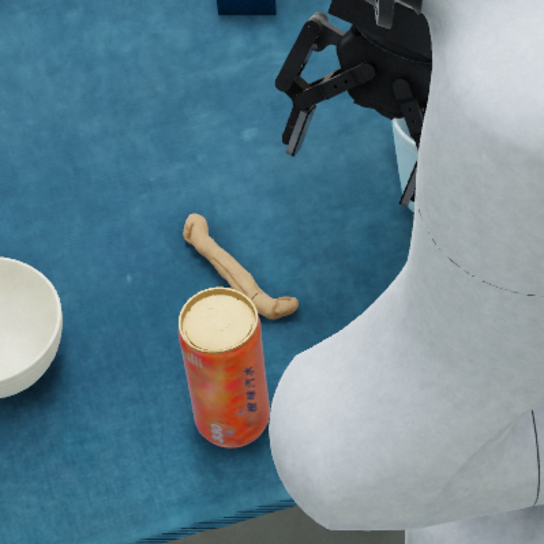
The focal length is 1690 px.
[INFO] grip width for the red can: 6 centimetres
